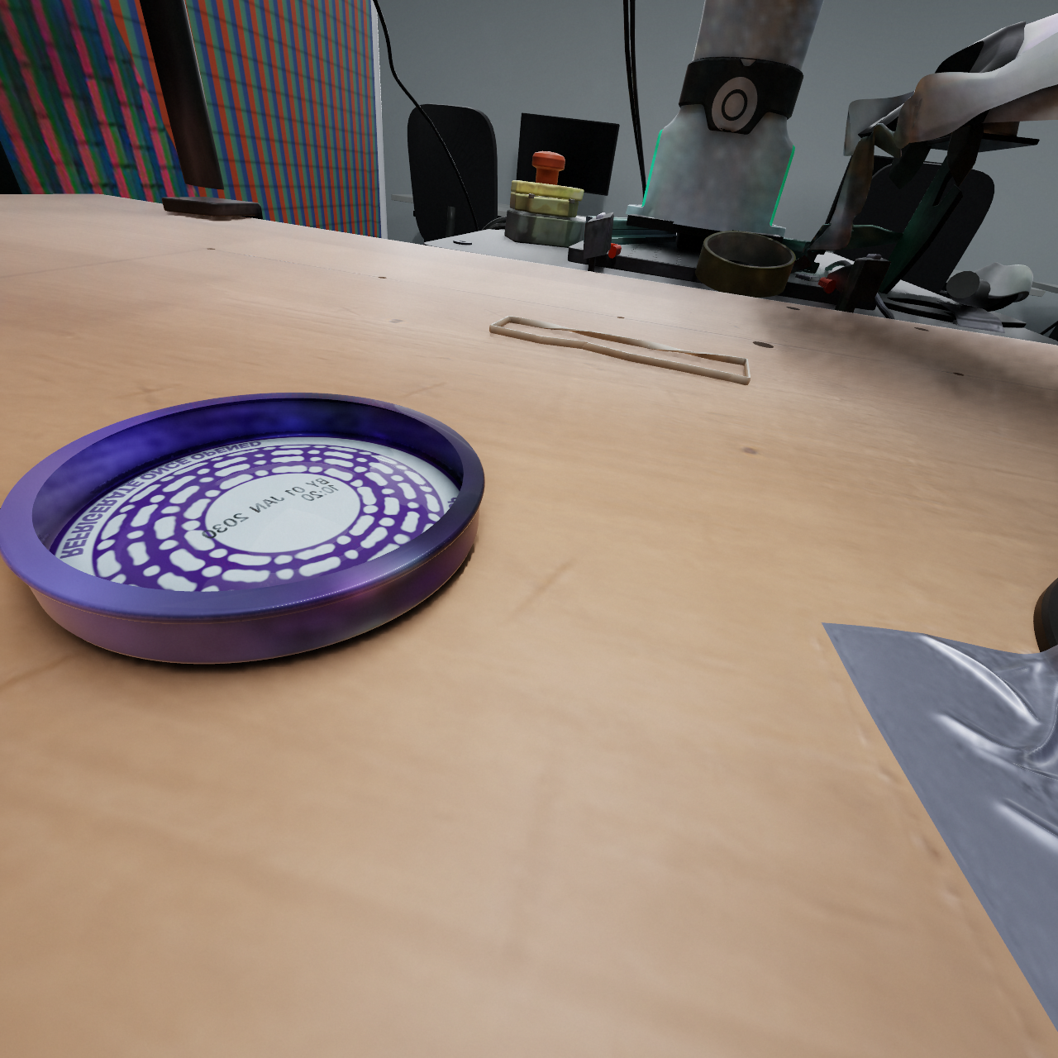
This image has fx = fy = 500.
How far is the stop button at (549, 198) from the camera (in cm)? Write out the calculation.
Real size: about 8.3 cm
Opposite edges: (510, 194), (578, 202)
Apparent size = sqrt((578 - 510)^2 + (202 - 194)^2) = 68 px
Depth = focal length * real size / apparent size = 500 * 8.3 / 68 = 61.0 cm
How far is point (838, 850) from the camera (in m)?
0.051
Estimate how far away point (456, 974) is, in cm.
4.0
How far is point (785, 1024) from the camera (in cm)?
4.0
